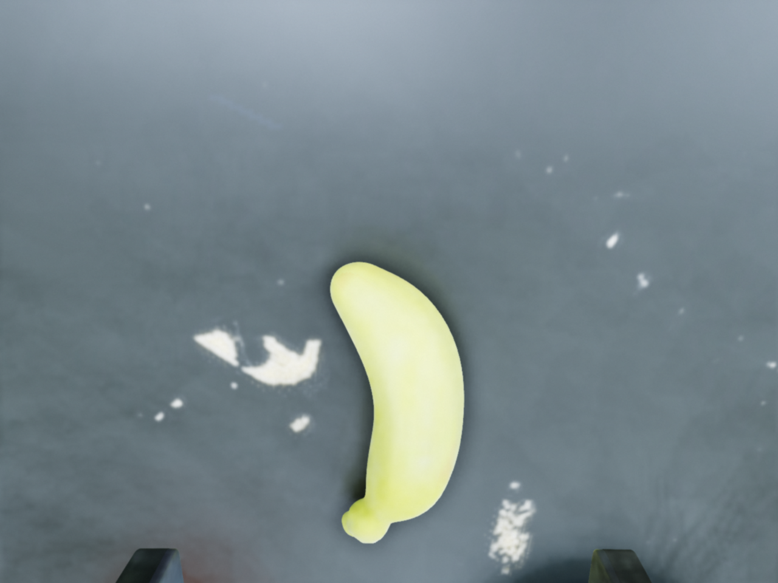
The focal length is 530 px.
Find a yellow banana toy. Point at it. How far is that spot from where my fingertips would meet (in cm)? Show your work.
Where the fingertips would meet: at (386, 553), depth ≈ 10.5 cm
Yellow banana toy: at (379, 310), depth ≈ 14.6 cm
Ahead = object depth - fingertip depth = 14.6 - 10.5 = 4.1 cm
Right of the fingertips ≈ -0.2 cm
Down from the fingertips ≈ -4.7 cm
Distance = √(ahead² + right² + down²) = √(4.1² + (-0.2)² + (-4.7)²) = 6.2 cm
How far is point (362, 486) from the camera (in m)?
0.189
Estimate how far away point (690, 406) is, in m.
0.178
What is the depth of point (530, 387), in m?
0.176
